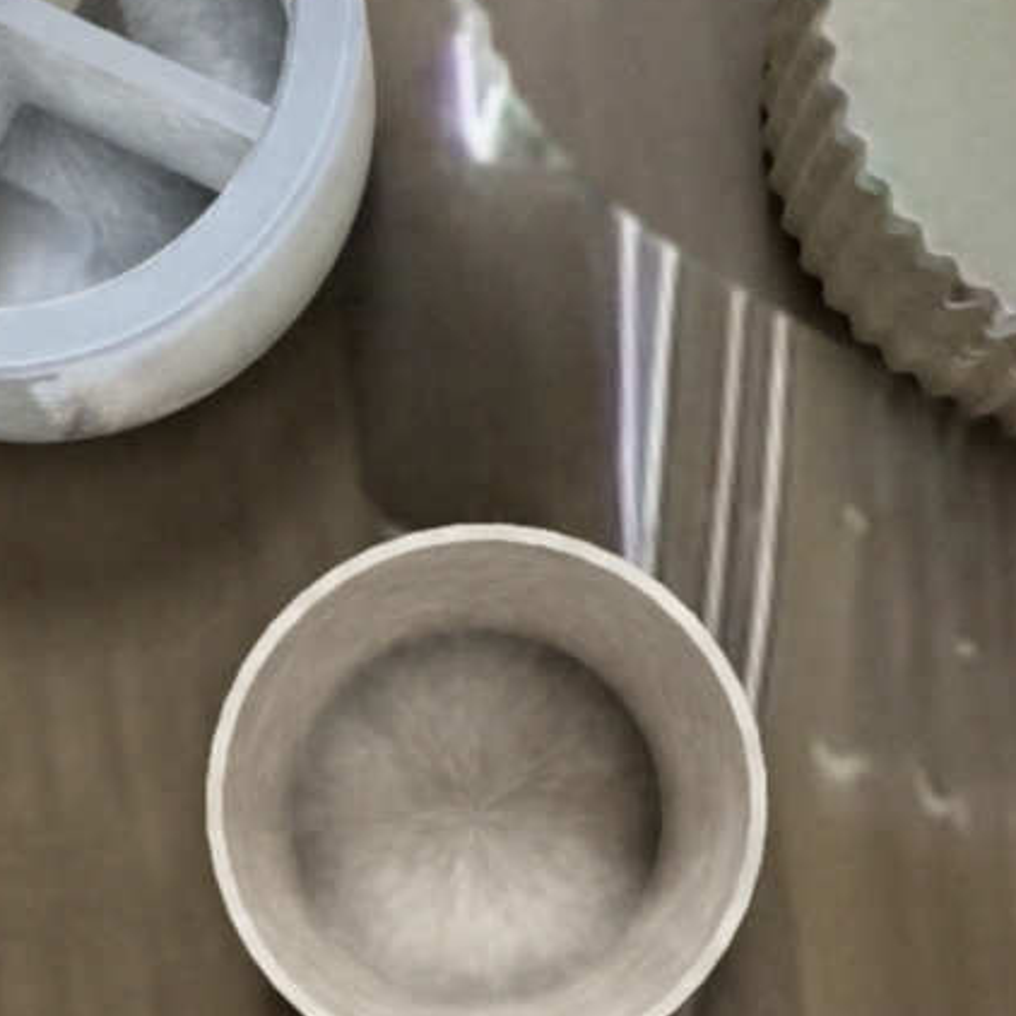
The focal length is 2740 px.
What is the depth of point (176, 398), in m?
0.33
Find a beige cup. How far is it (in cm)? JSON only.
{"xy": [564, 836], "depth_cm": 32.5}
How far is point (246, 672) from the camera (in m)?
0.28
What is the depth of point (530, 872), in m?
0.33
